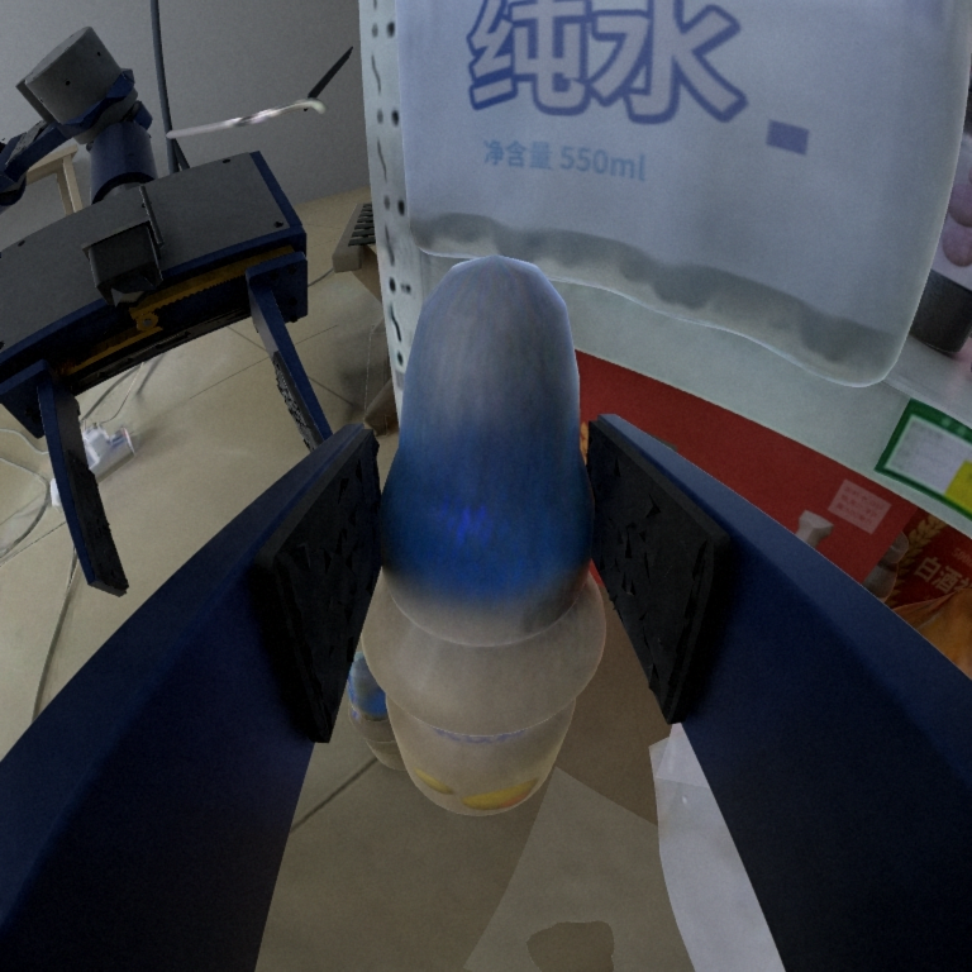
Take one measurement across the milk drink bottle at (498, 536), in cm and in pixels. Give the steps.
Physical span ≈ 3.5 cm
Opposite edges: (379, 519), (590, 550)
Apparent span = √((590 - 379)² + (550 - 519)²) = 213 px
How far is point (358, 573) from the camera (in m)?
0.069
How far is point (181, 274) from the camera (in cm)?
15.2
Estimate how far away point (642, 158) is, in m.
0.135
